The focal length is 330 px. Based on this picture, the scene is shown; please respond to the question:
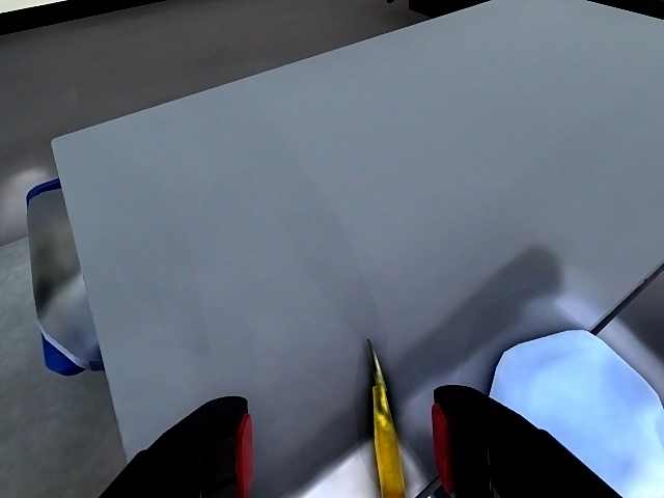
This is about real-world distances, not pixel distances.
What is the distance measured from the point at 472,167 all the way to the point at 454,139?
0.058m

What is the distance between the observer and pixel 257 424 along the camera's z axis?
0.226 m

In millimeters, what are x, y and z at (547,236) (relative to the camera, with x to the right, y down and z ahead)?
(211, -13, 321)

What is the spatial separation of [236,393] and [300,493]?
77mm

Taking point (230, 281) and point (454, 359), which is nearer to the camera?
point (454, 359)

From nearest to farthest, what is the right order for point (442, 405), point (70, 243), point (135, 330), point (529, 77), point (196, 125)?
point (442, 405) < point (135, 330) < point (196, 125) < point (529, 77) < point (70, 243)

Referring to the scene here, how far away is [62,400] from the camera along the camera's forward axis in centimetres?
95.4

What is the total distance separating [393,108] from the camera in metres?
0.475

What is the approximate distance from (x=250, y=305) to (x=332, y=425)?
0.385 ft

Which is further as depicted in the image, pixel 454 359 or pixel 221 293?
pixel 221 293

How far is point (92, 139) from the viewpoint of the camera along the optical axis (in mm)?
449

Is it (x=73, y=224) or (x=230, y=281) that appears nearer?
(x=230, y=281)

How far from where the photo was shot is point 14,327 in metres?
1.105

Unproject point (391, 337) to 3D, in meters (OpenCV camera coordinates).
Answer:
(0.048, 0.071, 0.262)

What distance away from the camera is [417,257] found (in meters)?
0.310

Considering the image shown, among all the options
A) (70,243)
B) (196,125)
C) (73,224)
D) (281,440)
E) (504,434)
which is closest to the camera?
(504,434)

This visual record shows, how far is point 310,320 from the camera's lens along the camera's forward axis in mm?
274

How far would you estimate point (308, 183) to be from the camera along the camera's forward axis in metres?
0.380

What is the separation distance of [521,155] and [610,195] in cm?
10.1

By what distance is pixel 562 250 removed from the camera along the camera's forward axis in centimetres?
31.0

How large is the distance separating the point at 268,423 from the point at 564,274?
28.0cm

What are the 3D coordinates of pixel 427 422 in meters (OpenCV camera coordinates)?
(0.066, 0.119, 0.224)

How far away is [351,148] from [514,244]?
22.0 centimetres
